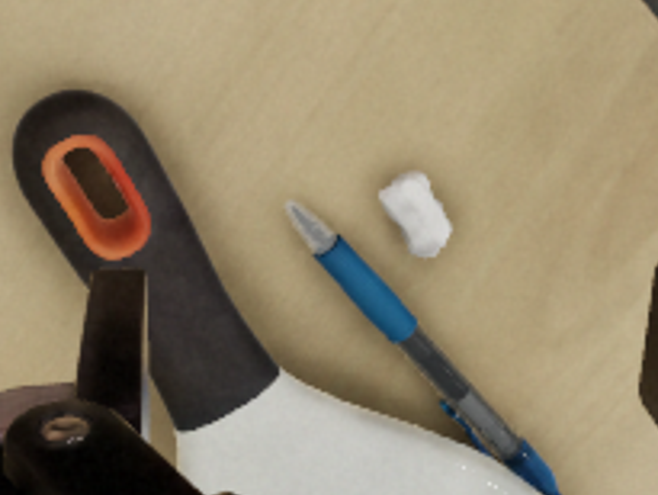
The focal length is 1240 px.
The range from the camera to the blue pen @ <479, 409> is 16 inches.
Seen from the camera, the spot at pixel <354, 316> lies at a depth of 16 inches.
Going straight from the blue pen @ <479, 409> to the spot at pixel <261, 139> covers 4 inches.
